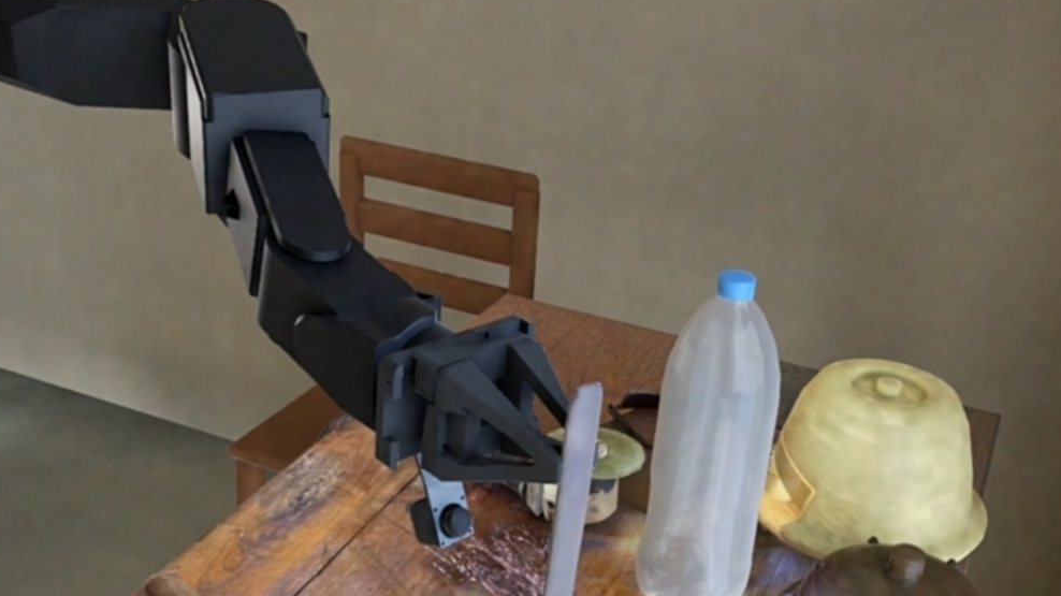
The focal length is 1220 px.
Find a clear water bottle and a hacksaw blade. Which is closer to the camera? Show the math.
Clear water bottle: pixel (717, 506), depth ≈ 106.1 cm
Hacksaw blade: pixel (578, 450), depth ≈ 61.6 cm
Depths: 61.6 < 106.1
Closer to the camera: hacksaw blade
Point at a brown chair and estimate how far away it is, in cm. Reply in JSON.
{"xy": [377, 160], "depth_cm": 197.3}
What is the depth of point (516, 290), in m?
1.959
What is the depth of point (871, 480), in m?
1.184
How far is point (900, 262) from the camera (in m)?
2.046
